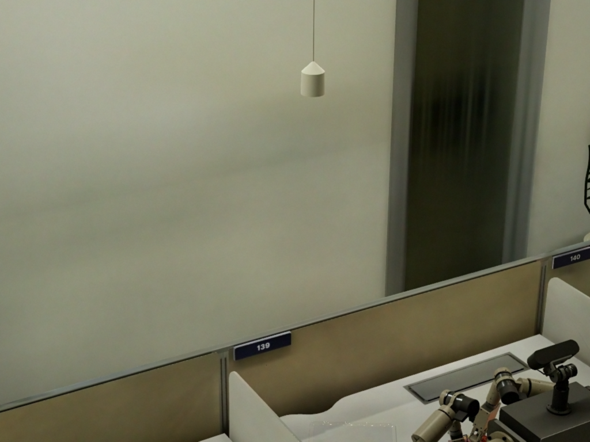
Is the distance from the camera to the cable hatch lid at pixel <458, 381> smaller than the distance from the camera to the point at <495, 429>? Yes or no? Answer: No
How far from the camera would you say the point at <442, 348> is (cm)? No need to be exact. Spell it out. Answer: Four hundred forty-two centimetres
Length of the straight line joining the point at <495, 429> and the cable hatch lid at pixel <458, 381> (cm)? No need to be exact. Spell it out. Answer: One hundred six centimetres
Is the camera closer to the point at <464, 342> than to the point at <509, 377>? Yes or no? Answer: No
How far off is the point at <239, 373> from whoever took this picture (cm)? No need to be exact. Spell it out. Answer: Three hundred ninety-six centimetres
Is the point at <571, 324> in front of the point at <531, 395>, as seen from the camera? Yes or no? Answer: No
